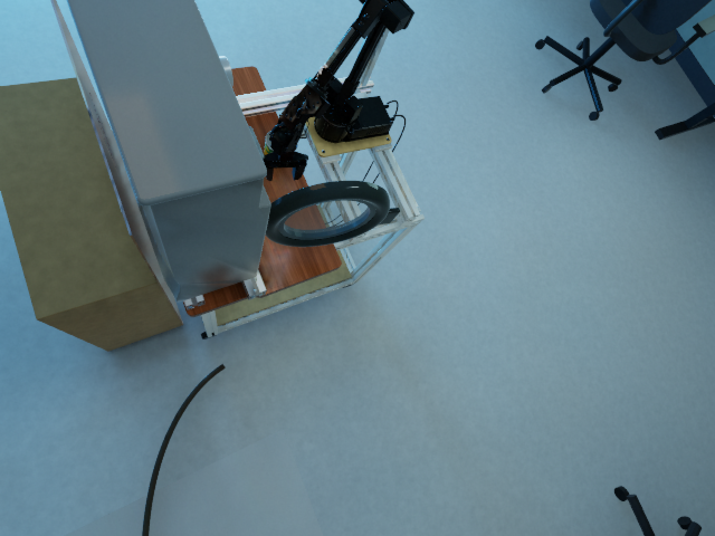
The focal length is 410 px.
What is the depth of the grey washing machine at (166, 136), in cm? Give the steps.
True size ≈ 14.2 cm
Edges: (120, 153), (242, 110)
Size in pixels = √((242 − 120)² + (153 − 110)²) = 129 px
Depth = focal length × true size ÷ size in pixels = 410 × 14.2 ÷ 129 = 45.1 cm
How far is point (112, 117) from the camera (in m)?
0.44
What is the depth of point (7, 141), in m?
1.00
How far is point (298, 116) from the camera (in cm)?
73.8
